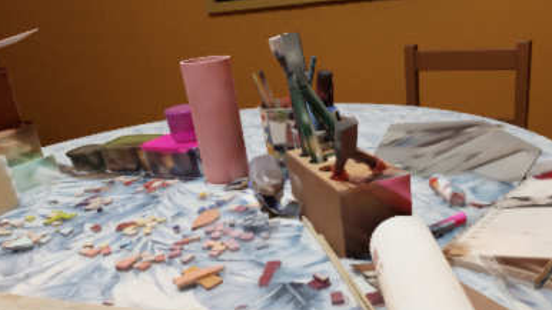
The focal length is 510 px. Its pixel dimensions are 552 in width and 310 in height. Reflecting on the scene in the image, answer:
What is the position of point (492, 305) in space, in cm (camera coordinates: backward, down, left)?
(-40.5, 12.8, -18.5)

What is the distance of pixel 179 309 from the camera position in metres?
0.490

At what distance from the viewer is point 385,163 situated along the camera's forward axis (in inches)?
22.56

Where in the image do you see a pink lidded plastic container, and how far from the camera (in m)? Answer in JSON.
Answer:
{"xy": [168, 159], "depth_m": 0.894}

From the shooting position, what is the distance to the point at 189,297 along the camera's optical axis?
50.7 centimetres

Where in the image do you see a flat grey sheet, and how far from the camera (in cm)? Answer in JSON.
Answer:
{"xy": [509, 159], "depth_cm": 74.0}

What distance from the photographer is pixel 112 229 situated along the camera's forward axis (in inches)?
28.15

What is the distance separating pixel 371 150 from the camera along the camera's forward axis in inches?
35.24

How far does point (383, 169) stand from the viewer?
554 millimetres

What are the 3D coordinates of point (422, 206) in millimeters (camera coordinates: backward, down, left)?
(-633, 66, -189)

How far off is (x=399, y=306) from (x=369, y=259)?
0.577ft

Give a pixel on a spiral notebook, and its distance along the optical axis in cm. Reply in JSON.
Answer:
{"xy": [522, 233], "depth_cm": 50.3}

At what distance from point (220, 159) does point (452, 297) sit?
529 mm

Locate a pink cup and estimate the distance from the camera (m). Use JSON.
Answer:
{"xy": [216, 133], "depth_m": 0.799}

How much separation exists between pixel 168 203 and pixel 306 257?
0.305m

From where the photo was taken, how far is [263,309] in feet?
1.527

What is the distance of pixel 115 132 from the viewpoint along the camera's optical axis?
1342 mm

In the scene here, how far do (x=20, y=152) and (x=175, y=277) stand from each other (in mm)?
536

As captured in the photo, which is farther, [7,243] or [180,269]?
[7,243]

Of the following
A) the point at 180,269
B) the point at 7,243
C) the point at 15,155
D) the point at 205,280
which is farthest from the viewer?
the point at 15,155

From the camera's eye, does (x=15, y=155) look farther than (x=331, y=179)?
Yes
